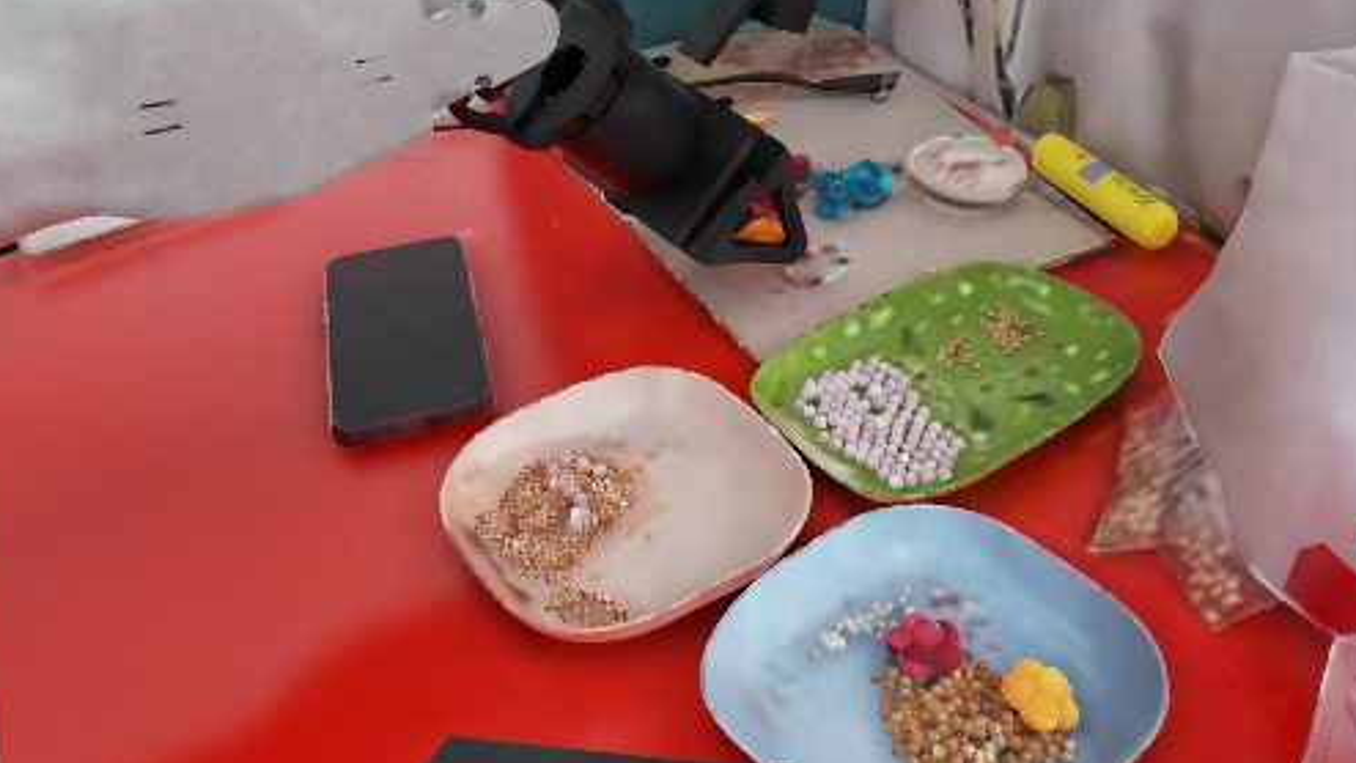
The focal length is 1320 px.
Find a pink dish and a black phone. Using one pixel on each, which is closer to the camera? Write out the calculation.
Pink dish: at (745, 467), depth ≈ 55.4 cm
Black phone: at (410, 380), depth ≈ 61.6 cm
Depths: 55.4 < 61.6
Closer: pink dish
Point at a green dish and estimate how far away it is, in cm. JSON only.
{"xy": [1082, 360], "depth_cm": 60.5}
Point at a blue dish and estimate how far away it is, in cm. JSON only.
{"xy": [978, 580], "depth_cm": 49.4}
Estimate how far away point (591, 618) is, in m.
0.497
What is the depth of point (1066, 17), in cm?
74.4
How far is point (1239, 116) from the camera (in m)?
0.639
